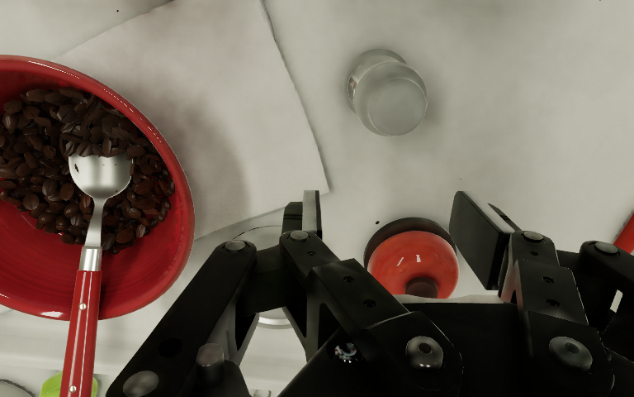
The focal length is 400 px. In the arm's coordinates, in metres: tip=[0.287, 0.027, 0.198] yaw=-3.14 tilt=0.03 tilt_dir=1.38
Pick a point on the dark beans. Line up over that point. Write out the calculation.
Dark beans: pixel (144, 184)
Going straight down, the gripper lands at: (355, 134)
Offset right in the picture ~ -0.138 m
Offset up in the picture ~ -0.030 m
Picture right, in the arm's axes = (cos(yaw), sin(yaw)) = (cos(-3.14), sin(-3.14)) = (-1.000, -0.002)
Picture up, in the arm's axes = (-sin(yaw), cos(yaw)) = (0.002, -1.000)
Move = offset right * picture right + offset up * picture up = -0.138 * (-1.000, -0.002) + (-0.030) * (0.002, -1.000) = (0.138, 0.030) m
Target = tip + move = (0.287, 0.027) + (0.138, 0.030) = (0.425, 0.057) m
Length of the move = sqrt(0.138**2 + 0.030**2) = 0.141 m
Lined up before moving (within 0.02 m)? 0.141 >= 0.02, so no
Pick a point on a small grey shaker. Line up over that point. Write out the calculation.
Small grey shaker: pixel (396, 105)
Going straight down, the gripper lands at: (355, 134)
Offset right in the picture ~ 0.010 m
Offset up in the picture ~ 0.035 m
Picture right, in the arm's axes = (cos(yaw), sin(yaw)) = (cos(-3.14), sin(-3.14)) = (-1.000, -0.002)
Picture up, in the arm's axes = (-sin(yaw), cos(yaw)) = (0.002, -1.000)
Move = offset right * picture right + offset up * picture up = 0.010 * (-1.000, -0.002) + 0.035 * (0.002, -1.000) = (-0.010, -0.035) m
Target = tip + move = (0.287, 0.027) + (-0.010, -0.035) = (0.277, -0.008) m
Length of the move = sqrt((-0.010)**2 + (-0.035)**2) = 0.036 m
Lined up before moving (within 0.02 m)? 0.036 >= 0.02, so no
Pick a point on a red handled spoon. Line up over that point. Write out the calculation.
Red handled spoon: pixel (75, 380)
Going straight down, the gripper lands at: (355, 134)
Offset right in the picture ~ -0.172 m
Offset up in the picture ~ -0.132 m
Picture right, in the arm's axes = (cos(yaw), sin(yaw)) = (cos(-3.14), sin(-3.14)) = (-1.000, -0.002)
Picture up, in the arm's axes = (-sin(yaw), cos(yaw)) = (0.002, -1.000)
Move = offset right * picture right + offset up * picture up = -0.172 * (-1.000, -0.002) + (-0.132) * (0.002, -1.000) = (0.172, 0.132) m
Target = tip + move = (0.287, 0.027) + (0.172, 0.132) = (0.459, 0.159) m
Length of the move = sqrt(0.172**2 + 0.132**2) = 0.217 m
Lined up before moving (within 0.02 m)? 0.217 >= 0.02, so no
